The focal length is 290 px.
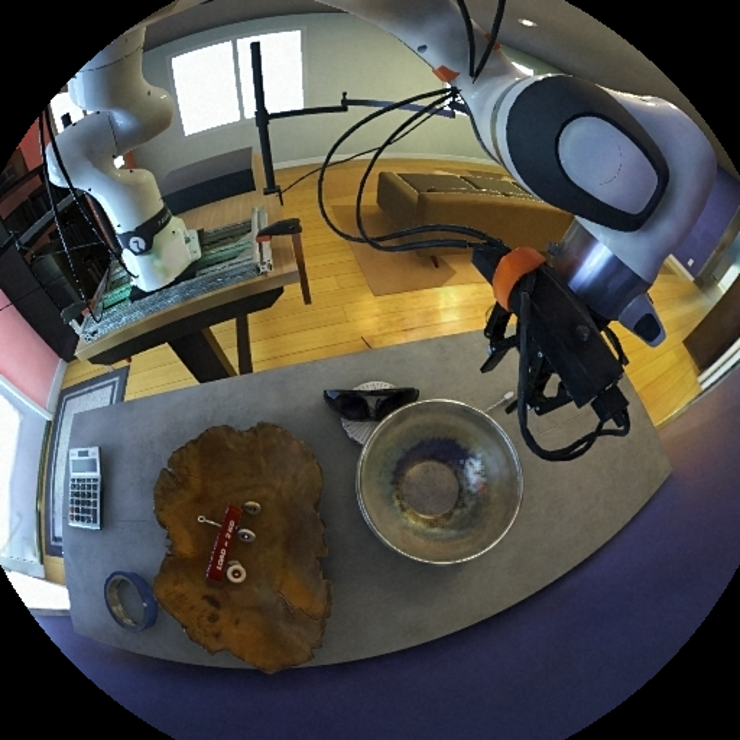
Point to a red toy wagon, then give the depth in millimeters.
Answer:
[216, 565], 228 millimeters

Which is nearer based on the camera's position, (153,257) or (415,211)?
(153,257)

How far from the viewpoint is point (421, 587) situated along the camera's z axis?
0.281m

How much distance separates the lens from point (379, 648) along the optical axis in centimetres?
23.3

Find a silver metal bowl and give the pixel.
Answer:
[422,486]

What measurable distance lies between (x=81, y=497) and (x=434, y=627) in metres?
0.578

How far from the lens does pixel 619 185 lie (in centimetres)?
9.0

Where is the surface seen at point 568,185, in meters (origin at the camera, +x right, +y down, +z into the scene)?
(0.105, -0.097, 0.104)

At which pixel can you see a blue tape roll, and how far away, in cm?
(120, 575), 21.9 cm

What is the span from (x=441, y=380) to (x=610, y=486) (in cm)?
36.3

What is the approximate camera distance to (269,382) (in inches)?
17.16

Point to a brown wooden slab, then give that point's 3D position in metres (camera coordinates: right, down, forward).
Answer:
(286, 583), at (-0.094, 0.241, 0.254)

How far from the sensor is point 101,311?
0.436 m

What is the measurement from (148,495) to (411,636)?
0.417m

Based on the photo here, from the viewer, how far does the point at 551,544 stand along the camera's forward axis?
301 mm

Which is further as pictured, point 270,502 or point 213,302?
point 213,302

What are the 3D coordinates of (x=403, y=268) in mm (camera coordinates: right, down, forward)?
(222, -667, 1796)

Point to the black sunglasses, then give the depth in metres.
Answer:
(356,402), 0.376 metres

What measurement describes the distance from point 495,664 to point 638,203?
1.232ft

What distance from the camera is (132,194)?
0.305m

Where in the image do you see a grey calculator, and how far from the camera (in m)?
(87, 470), 0.300 m

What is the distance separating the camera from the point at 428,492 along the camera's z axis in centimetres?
35.1

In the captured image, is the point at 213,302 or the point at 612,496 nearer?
the point at 612,496
